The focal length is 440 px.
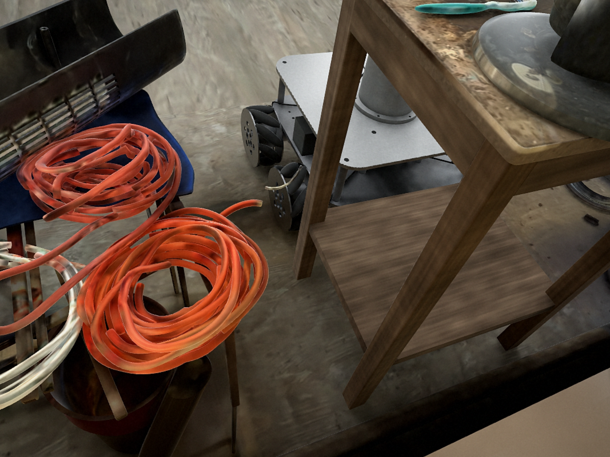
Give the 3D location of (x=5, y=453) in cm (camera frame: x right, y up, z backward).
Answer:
(-55.3, -41.5, -82.7)

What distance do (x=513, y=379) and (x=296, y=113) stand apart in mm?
934

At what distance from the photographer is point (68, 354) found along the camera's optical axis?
29.49 inches

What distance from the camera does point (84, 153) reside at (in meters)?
0.53

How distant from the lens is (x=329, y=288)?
114.1 centimetres

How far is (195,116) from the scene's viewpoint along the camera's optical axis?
1.51 m

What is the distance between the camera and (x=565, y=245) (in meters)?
1.35

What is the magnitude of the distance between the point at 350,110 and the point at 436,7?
263mm

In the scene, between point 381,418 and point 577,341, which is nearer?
point 381,418

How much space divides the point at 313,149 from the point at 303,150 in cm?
2.8

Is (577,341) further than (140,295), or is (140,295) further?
(577,341)

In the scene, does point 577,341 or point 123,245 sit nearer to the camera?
point 123,245

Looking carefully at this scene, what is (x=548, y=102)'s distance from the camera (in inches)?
15.59

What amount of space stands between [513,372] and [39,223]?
1.23m

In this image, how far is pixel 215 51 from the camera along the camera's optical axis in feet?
5.87

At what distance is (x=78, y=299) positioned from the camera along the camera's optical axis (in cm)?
40.9

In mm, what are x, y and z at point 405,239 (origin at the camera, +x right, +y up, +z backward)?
(225, -25, -979)

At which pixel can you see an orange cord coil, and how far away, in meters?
[227, 280], 0.434 meters
